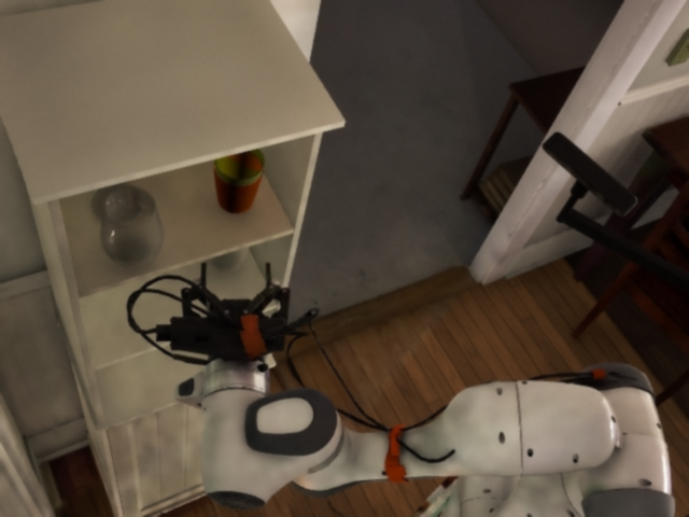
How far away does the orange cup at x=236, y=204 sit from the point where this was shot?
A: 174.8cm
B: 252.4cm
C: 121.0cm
C
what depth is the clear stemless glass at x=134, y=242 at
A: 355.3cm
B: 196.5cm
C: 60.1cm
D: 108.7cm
D
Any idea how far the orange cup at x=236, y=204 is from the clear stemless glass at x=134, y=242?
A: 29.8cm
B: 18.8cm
B
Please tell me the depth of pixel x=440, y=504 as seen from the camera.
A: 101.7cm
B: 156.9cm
B
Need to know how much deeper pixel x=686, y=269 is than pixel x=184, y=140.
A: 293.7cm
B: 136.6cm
B
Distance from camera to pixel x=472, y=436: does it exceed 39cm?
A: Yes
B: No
A
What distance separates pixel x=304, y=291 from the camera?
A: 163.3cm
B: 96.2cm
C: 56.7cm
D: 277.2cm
D
